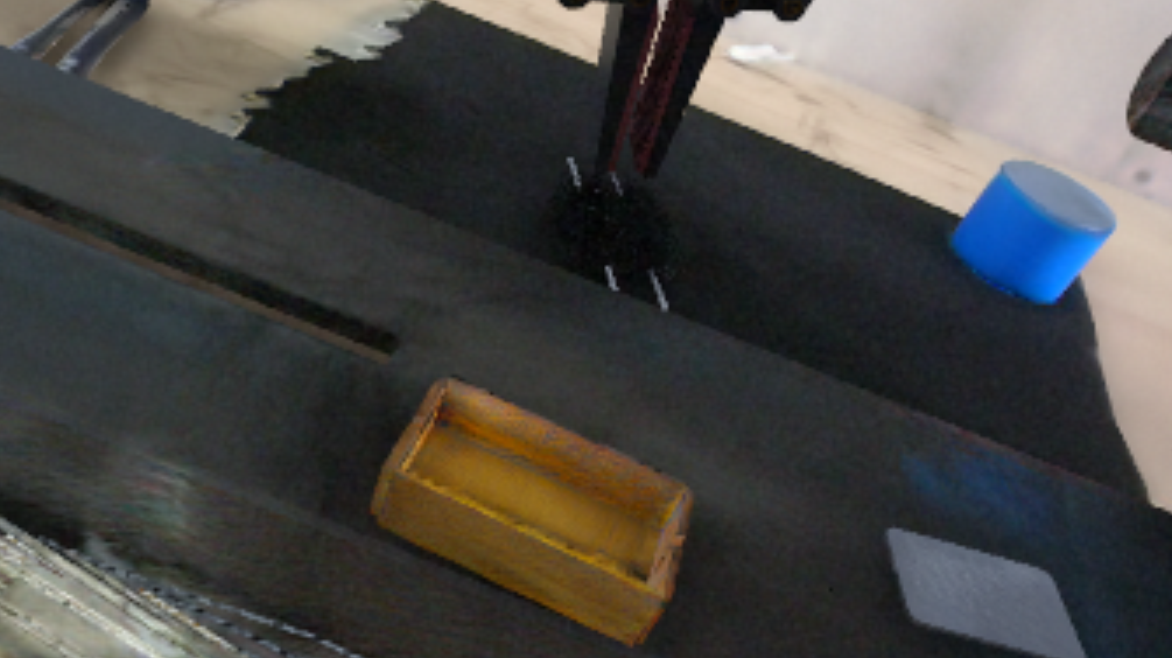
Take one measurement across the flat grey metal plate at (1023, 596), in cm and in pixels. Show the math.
Actual span ≈ 3.9 cm
Edges: (895, 573), (1069, 621)
Apparent span = √((1069 - 895)² + (621 - 573)²) = 180 px
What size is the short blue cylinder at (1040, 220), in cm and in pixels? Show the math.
Actual span ≈ 5.7 cm
Edges: (994, 286), (1070, 178)
Apparent span = √((1070 - 994)² + (286 - 178)²) = 132 px
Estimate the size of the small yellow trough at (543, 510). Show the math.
Actual span ≈ 5.2 cm
Edges: (399, 444), (678, 573)
Apparent span = √((678 - 399)² + (573 - 444)²) = 307 px
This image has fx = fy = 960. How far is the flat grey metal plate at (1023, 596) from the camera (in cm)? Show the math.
Distance from the camera = focal length · actual span / apparent span = 960 · 3.9 / 180 = 20.8 cm
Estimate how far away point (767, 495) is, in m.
0.203
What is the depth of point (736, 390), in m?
0.227
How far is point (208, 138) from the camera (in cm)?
24.4
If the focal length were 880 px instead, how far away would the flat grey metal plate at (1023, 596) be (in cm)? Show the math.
Distance from the camera = focal length · actual span / apparent span = 880 · 3.9 / 180 = 19.1 cm
